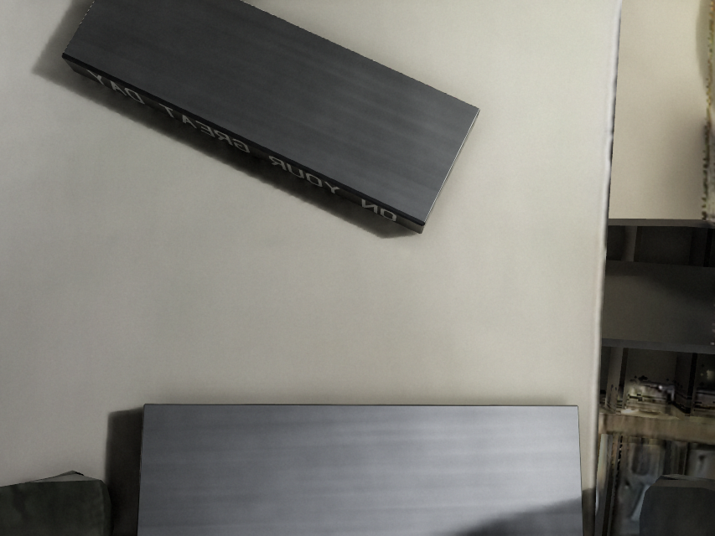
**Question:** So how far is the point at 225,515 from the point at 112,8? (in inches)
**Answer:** That's roughly 3.5 inches.

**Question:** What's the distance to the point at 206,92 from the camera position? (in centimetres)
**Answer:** 13.6 centimetres.

